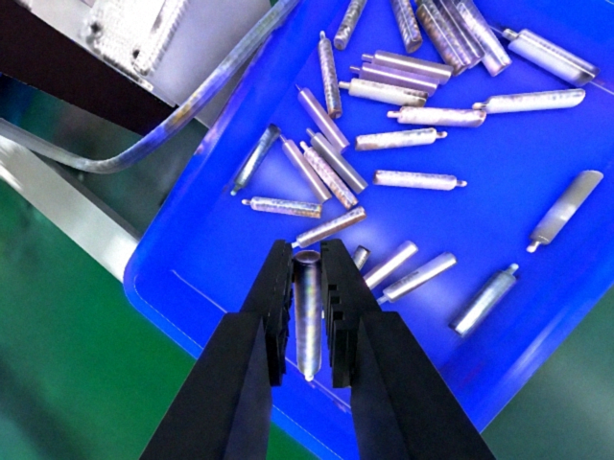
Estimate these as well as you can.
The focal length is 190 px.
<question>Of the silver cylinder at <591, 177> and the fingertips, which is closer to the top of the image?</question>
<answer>the silver cylinder at <591, 177></answer>
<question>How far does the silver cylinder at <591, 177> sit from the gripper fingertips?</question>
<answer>8.0 in</answer>
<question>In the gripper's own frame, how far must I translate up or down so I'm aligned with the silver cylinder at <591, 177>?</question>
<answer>up by 0.8 in</answer>
